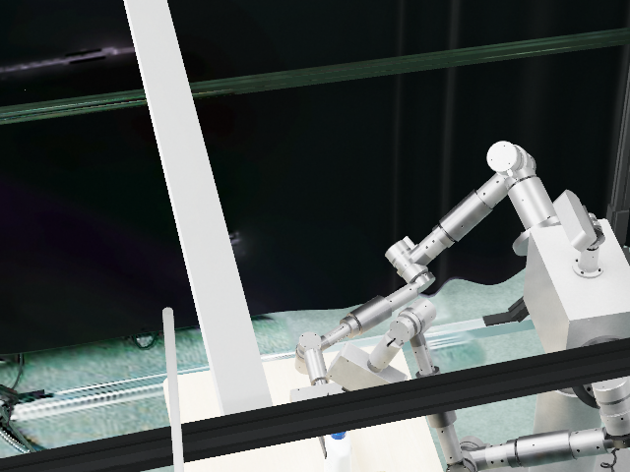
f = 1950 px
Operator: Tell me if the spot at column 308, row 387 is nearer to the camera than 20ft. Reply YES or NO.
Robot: YES.
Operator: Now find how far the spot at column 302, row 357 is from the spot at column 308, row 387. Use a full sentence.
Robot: The distance separating the spot at column 308, row 387 and the spot at column 302, row 357 is roughly 0.4ft.
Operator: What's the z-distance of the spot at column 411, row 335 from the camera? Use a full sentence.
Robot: The spot at column 411, row 335 appears at a camera distance of 12.9ft.
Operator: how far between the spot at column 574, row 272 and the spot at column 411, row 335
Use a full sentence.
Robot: The distance from the spot at column 574, row 272 to the spot at column 411, row 335 is 1.6ft.
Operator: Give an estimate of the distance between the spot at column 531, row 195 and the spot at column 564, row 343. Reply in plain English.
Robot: Straight-line distance, the spot at column 531, row 195 to the spot at column 564, row 343: 1.4ft.
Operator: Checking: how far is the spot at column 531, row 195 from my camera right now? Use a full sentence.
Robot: The camera depth at the spot at column 531, row 195 is 14.7ft.
